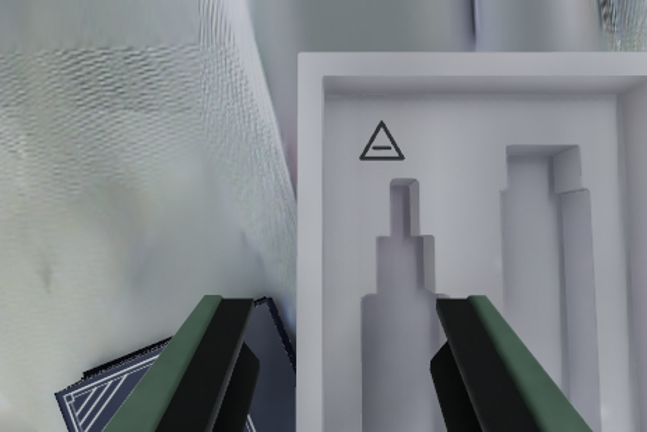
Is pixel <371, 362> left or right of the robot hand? right
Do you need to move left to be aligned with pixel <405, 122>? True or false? false
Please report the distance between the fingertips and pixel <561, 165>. 124mm
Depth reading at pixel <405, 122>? 154mm
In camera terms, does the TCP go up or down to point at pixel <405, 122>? up
